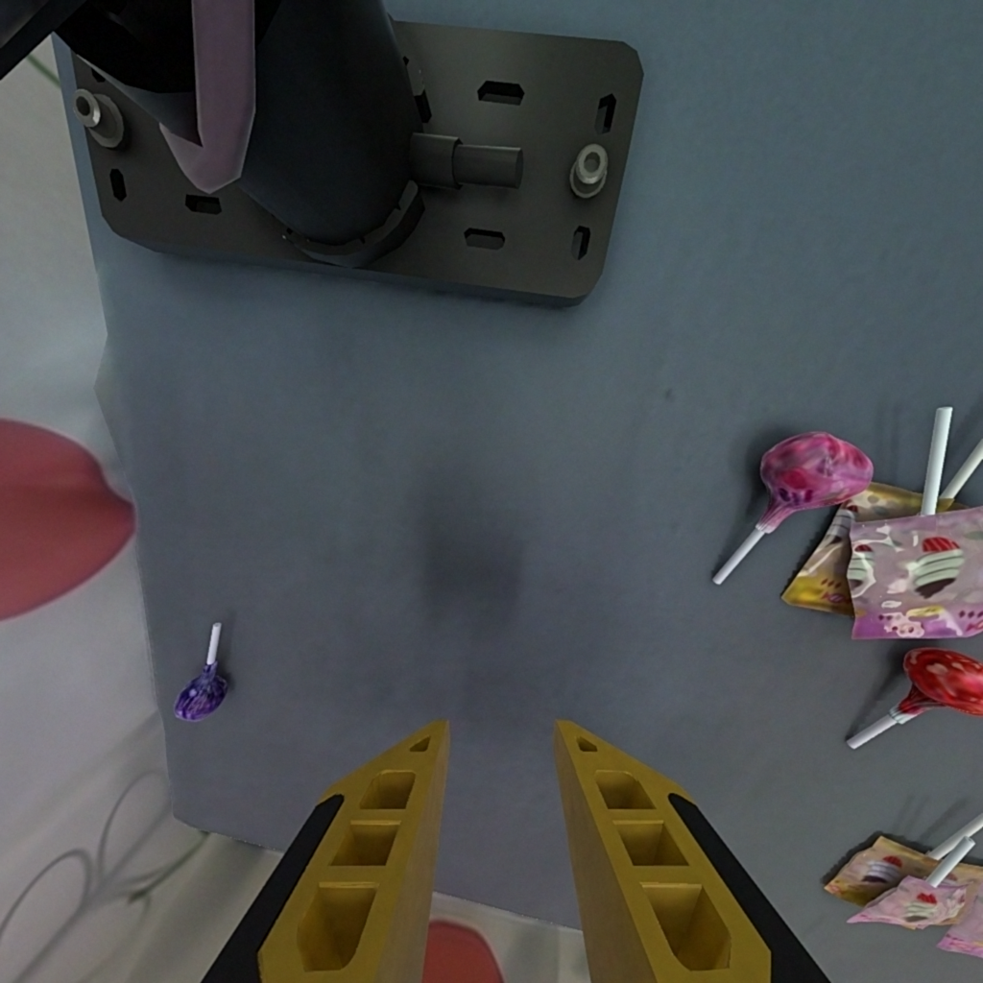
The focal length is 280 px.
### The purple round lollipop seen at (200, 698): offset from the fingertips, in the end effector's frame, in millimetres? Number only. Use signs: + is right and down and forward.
[-189, 70, 66]

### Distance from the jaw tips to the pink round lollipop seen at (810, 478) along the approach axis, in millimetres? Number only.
32

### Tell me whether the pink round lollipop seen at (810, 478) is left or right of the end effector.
right

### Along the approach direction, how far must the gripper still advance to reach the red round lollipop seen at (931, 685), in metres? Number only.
0.032

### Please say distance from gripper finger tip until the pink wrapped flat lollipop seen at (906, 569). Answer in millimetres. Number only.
183

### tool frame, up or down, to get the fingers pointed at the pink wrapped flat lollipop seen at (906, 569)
up

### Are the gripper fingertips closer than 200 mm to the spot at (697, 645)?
Yes.

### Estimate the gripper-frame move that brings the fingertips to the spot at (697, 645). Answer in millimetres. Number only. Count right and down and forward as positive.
[113, 21, 58]

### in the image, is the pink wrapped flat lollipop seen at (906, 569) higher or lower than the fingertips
Higher.

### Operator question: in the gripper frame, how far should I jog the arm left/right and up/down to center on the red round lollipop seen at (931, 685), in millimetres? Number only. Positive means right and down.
[204, 18]

